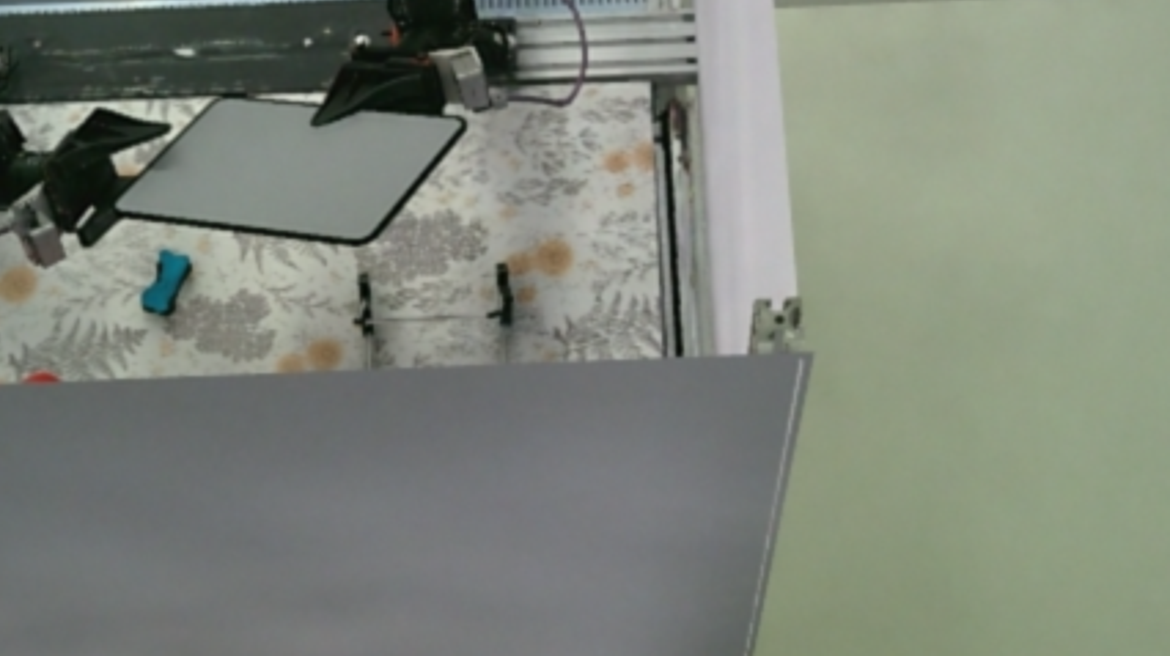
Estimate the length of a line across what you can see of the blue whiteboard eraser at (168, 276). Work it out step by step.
Actual size ~ 7.2 cm
Opposite edges: (153, 312), (178, 255)
Apparent size = sqrt((178 - 153)**2 + (312 - 255)**2) = 62 px
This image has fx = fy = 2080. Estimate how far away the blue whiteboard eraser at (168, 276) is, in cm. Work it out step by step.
Depth = focal length * actual size / apparent size = 2080 * 7.2 / 62 = 241.5 cm
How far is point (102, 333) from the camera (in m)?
2.346
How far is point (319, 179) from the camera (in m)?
1.967
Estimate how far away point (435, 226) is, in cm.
239.1
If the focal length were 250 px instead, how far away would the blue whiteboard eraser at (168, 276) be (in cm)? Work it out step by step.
Depth = focal length * actual size / apparent size = 250 * 7.2 / 62 = 29.0 cm
